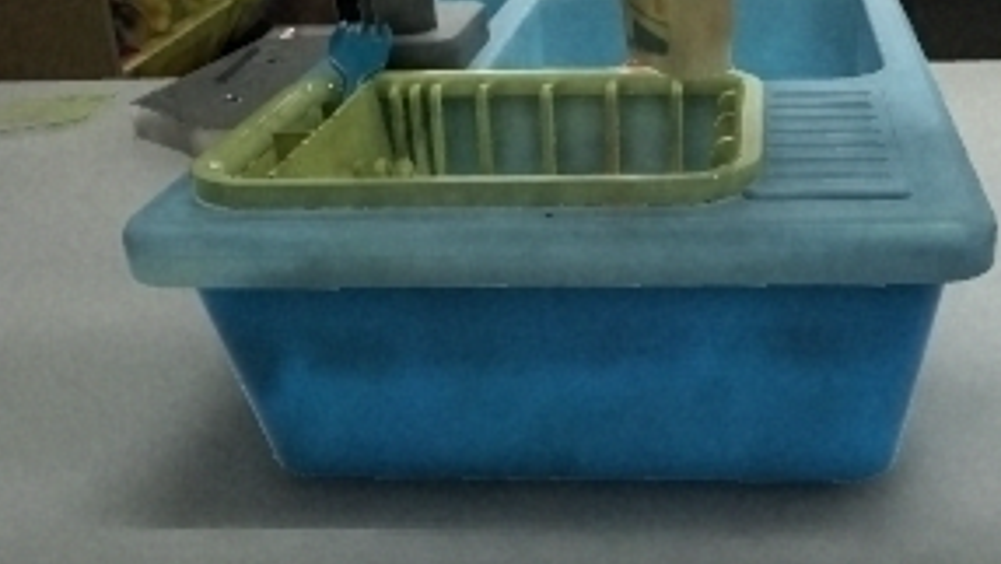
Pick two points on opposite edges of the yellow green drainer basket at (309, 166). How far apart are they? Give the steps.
Physical size ≈ 18.2 cm
Edges: (217, 141), (762, 135)
Size in pixels = √((762 - 217)² + (141 - 135)²) = 545 px
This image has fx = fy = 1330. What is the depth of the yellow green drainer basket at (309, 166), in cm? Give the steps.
Depth = focal length × physical size / size in pixels = 1330 × 18.2 / 545 = 44.4 cm
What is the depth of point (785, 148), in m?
0.445
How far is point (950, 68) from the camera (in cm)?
94.4
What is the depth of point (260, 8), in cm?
194.1
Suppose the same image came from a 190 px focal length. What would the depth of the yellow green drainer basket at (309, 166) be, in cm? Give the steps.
Depth = focal length × physical size / size in pixels = 190 × 18.2 / 545 = 6.3 cm
